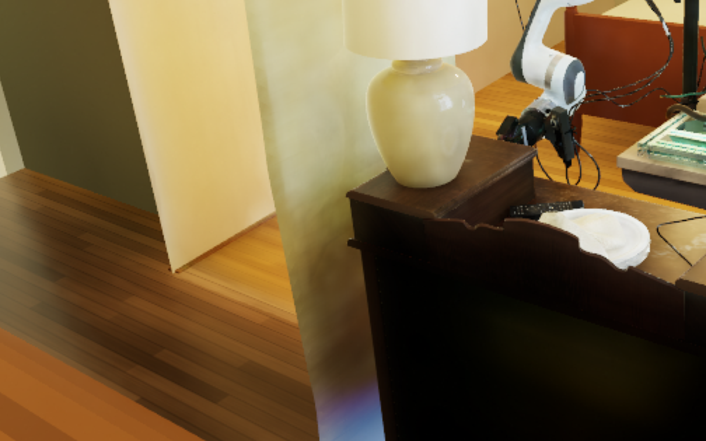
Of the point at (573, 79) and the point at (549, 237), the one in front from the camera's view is the point at (549, 237).
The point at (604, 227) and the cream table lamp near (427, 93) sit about 0.4 m from each other.
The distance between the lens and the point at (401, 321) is 2.4 m.
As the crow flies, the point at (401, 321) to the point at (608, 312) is 0.6 m.
